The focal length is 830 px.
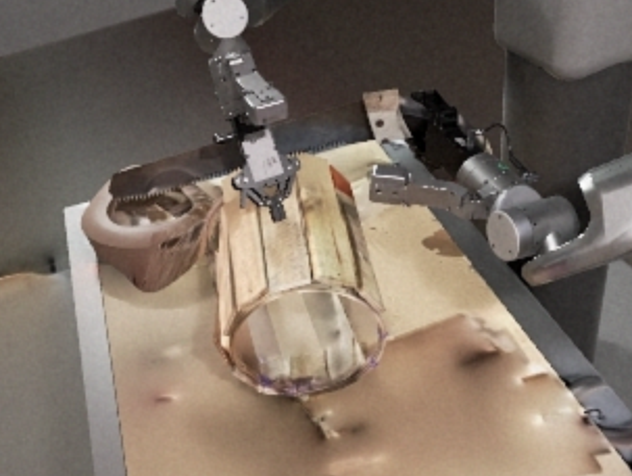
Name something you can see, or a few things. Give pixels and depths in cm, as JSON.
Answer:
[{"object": "pruning saw", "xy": [372, 111], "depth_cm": 113.4}]

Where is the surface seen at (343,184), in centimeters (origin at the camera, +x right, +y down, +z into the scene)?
(3.6, -7.7, 123.9)

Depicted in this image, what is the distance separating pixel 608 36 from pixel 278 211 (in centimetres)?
46.4

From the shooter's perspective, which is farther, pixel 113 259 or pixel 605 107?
pixel 113 259

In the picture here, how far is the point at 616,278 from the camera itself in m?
1.697

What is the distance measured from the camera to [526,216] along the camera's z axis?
941mm

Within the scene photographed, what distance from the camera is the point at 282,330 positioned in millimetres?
1209

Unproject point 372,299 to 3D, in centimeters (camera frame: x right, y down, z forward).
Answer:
(6.5, 7.5, 102.2)

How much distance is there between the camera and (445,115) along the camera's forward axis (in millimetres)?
1099

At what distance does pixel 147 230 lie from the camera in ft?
4.406

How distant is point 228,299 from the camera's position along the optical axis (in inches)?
41.08

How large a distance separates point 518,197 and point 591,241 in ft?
0.351

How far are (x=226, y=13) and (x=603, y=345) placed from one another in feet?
3.062

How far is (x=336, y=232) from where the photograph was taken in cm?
108.8

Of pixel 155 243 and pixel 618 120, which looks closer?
pixel 618 120

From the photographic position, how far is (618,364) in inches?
59.67

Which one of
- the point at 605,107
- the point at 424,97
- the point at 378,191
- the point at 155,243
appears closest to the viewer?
the point at 378,191

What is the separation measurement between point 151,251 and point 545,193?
602mm
